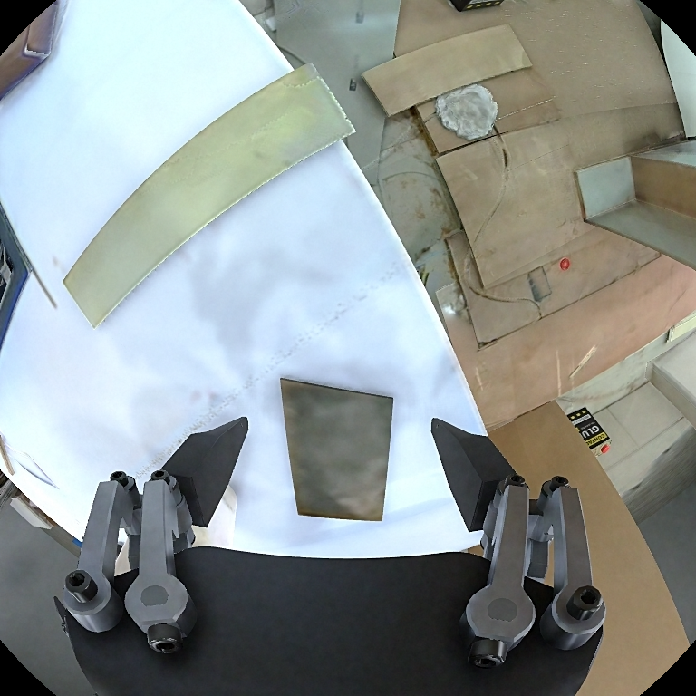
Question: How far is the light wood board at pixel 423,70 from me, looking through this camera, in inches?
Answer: 22.5 inches

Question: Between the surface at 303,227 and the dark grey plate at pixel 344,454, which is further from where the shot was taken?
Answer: the dark grey plate at pixel 344,454

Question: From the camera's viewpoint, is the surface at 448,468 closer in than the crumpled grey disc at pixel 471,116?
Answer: yes

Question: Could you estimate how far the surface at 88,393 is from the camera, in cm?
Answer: 14.7 centimeters

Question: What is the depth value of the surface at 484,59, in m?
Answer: 0.537 meters

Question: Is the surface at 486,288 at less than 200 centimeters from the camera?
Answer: yes

